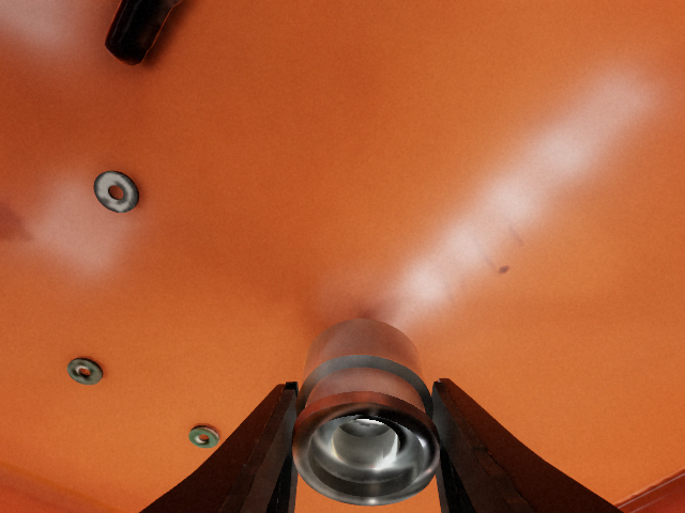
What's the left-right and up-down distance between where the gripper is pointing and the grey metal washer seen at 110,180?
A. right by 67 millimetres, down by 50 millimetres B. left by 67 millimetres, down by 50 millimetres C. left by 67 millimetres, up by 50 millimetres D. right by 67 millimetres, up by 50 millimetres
C

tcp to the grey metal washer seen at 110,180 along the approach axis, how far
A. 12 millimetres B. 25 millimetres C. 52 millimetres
B

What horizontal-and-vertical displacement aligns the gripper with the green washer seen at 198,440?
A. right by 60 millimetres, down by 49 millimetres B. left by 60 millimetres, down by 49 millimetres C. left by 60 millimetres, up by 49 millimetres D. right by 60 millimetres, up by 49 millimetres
B

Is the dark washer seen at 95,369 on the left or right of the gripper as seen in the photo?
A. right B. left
B

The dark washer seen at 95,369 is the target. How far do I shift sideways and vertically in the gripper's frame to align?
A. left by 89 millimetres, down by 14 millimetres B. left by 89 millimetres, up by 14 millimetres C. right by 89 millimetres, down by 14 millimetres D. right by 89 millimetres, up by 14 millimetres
A

